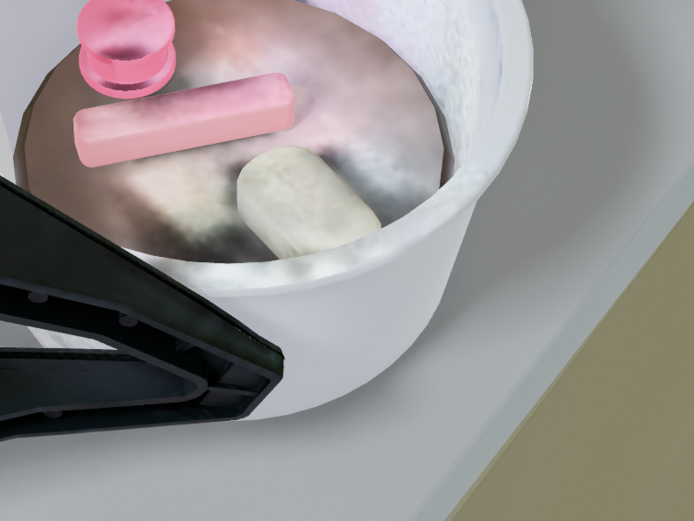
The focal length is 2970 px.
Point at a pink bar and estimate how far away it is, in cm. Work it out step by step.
Location: (225, 118)
Edges: (74, 140), (294, 98)
Size in the image = √((294 − 74)² + (140 − 98)²) = 224 px
Actual size ≈ 3.6 cm
Depth = focal length × actual size / size in the image = 2970 × 3.6 / 224 = 47.7 cm
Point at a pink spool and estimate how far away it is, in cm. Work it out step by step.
Location: (129, 63)
Edges: (80, 49), (174, 49)
Size in the image = 174 − 80 = 94 px
Actual size ≈ 1.5 cm
Depth = focal length × actual size / size in the image = 2970 × 1.5 / 94 = 47.4 cm
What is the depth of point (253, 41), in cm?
49.6
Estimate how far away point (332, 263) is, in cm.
43.6
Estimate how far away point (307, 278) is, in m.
0.434
